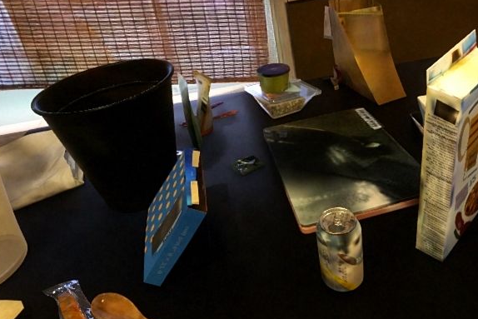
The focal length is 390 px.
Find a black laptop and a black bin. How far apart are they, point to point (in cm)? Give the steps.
Black laptop: pixel (334, 157), depth ≈ 88.2 cm
Black bin: pixel (121, 150), depth ≈ 75.1 cm
Gap in the image plane ≈ 43.0 cm
Depth gap = 88.2 − 75.1 = 13.1 cm
Total distance = √(gap in the image plane² + depth gap²) = √(43.0² + 13.1²) = 45.0 cm
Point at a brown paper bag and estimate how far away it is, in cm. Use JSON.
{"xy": [361, 12], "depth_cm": 103.3}
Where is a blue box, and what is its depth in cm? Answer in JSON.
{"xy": [166, 238], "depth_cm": 64.4}
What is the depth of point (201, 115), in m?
1.07
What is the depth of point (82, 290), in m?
0.68
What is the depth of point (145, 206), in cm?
84.8
